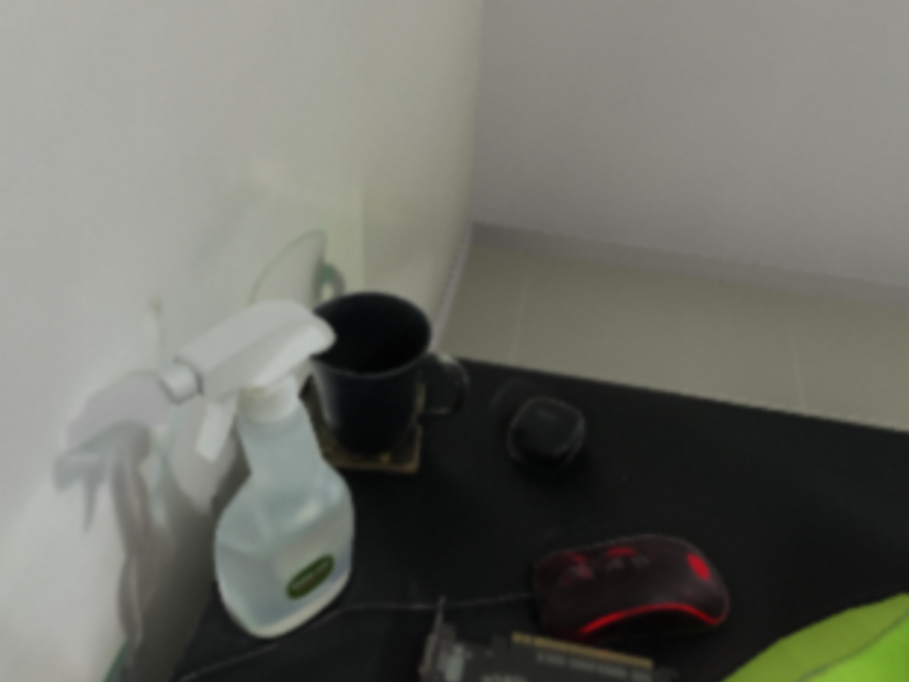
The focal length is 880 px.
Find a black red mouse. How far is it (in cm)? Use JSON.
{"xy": [659, 594], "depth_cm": 56.8}
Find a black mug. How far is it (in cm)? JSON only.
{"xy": [364, 326], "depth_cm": 68.7}
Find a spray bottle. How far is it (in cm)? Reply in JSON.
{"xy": [293, 488], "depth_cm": 50.5}
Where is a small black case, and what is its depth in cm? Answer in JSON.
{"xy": [541, 441], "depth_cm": 67.2}
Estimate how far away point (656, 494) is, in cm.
67.1
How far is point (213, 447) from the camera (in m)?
0.45
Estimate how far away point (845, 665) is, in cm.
52.6
